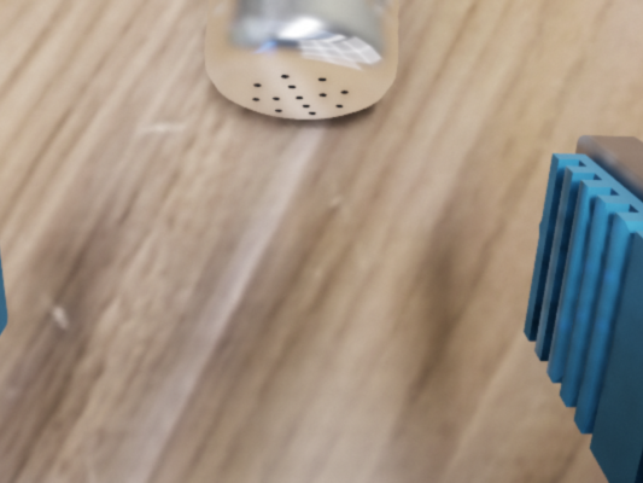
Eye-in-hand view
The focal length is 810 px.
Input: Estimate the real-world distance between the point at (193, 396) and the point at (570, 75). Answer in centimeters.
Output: About 9.7 centimeters
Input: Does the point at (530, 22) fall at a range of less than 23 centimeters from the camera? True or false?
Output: True
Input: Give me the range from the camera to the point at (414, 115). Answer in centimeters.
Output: About 16.0 centimeters
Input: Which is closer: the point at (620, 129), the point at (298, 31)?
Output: The point at (298, 31)
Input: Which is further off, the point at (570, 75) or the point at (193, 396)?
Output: The point at (570, 75)
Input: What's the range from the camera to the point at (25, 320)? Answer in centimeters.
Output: About 14.5 centimeters
